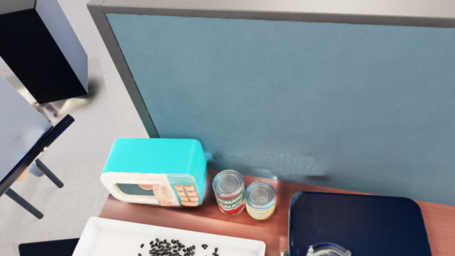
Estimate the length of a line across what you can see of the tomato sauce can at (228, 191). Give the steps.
Physical span ≈ 10.4 cm
Edge pixels: (226, 169), (231, 215)
Span in the image = √((231 - 226)² + (215 - 169)²) = 46 px
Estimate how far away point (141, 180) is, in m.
0.671
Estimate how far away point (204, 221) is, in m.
0.725
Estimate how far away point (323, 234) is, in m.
0.615
